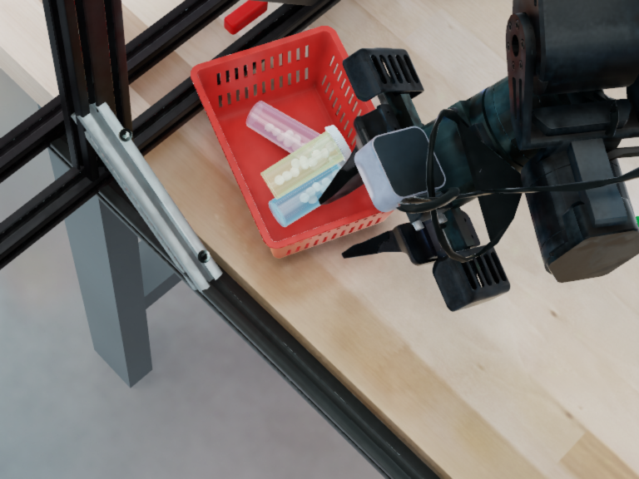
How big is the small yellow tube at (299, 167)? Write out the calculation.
Actual size ≈ 5.7 cm
Edges: (268, 187), (336, 144)
Apparent size = √((336 − 268)² + (187 − 144)²) = 80 px
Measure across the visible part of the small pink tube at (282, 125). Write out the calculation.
Actual size ≈ 2.2 cm
Edges: (273, 142), (288, 116)
Apparent size = √((288 − 273)² + (142 − 116)²) = 30 px
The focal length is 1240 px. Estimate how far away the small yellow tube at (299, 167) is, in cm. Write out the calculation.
Depth = focal length × actual size / apparent size = 1240 × 5.7 / 80 = 88.3 cm
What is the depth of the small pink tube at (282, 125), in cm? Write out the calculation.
Depth = focal length × actual size / apparent size = 1240 × 2.2 / 30 = 90.9 cm
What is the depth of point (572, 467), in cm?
84.6
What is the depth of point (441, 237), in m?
0.723
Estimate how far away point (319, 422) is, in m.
1.703
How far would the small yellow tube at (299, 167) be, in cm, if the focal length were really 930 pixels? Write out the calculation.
Depth = focal length × actual size / apparent size = 930 × 5.7 / 80 = 66.3 cm
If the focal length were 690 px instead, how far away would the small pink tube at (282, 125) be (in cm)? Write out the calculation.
Depth = focal length × actual size / apparent size = 690 × 2.2 / 30 = 50.6 cm
